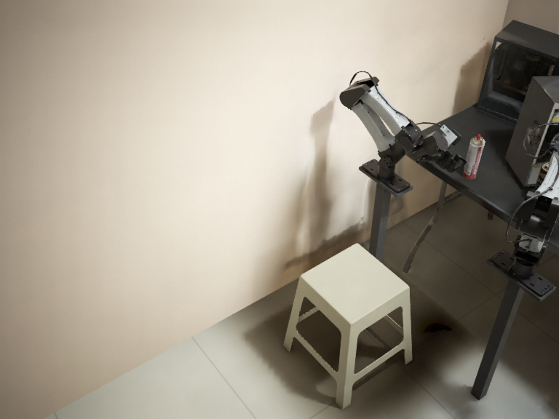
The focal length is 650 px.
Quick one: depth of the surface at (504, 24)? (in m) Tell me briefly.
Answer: 2.85 metres, roughly.
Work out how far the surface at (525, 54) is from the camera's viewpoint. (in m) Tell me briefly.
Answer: Estimated at 2.63 metres.
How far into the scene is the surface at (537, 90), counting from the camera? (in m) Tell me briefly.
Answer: Looks like 2.23 metres.
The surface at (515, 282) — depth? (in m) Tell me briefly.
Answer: It's 2.04 metres away.
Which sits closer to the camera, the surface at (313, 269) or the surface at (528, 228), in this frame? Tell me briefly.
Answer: Closer: the surface at (528, 228)
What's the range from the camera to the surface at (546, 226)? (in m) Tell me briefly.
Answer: Around 1.71 metres.
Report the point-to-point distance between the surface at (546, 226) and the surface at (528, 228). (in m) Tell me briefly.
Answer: About 0.05 metres, straight-line.
